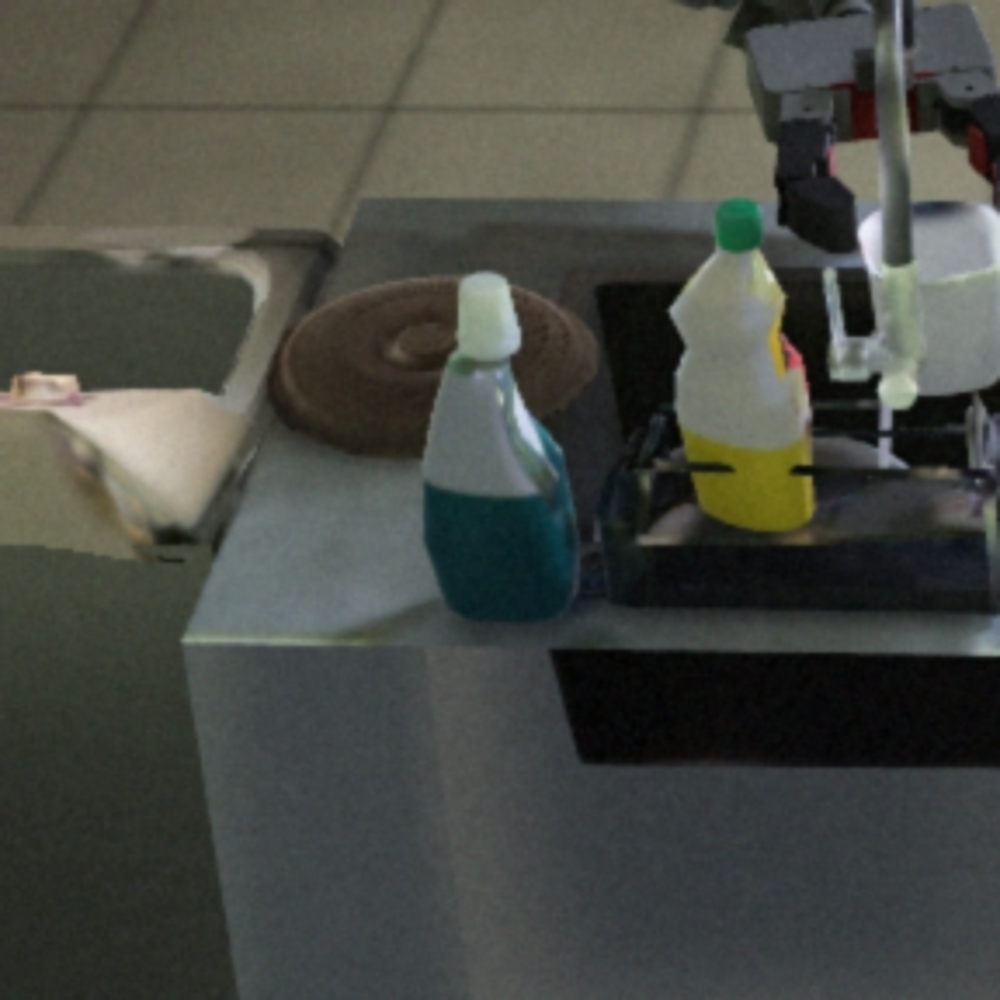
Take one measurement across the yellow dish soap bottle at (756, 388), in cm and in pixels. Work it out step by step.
Real span: about 8.8 cm
Edges: (677, 393), (805, 385)
Apparent span = sqrt((805 - 677)^2 + (393 - 385)^2) = 128 px
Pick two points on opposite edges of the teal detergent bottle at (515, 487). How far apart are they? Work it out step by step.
Real span: about 10.0 cm
Edges: (423, 487), (568, 487)
Apparent span = 568 - 423 = 145 px
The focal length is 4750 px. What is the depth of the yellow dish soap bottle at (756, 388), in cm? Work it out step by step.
Distance = focal length * real span / apparent span = 4750 * 8.8 / 128 = 326.6 cm
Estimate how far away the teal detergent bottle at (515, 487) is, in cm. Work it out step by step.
Distance = focal length * real span / apparent span = 4750 * 10.0 / 145 = 327.6 cm
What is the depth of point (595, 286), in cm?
373.4
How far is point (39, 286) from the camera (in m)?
3.847
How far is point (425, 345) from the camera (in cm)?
361.1
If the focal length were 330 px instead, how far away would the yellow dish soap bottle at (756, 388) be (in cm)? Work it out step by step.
Distance = focal length * real span / apparent span = 330 * 8.8 / 128 = 22.7 cm
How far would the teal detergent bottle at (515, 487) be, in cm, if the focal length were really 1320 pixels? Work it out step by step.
Distance = focal length * real span / apparent span = 1320 * 10.0 / 145 = 91.0 cm
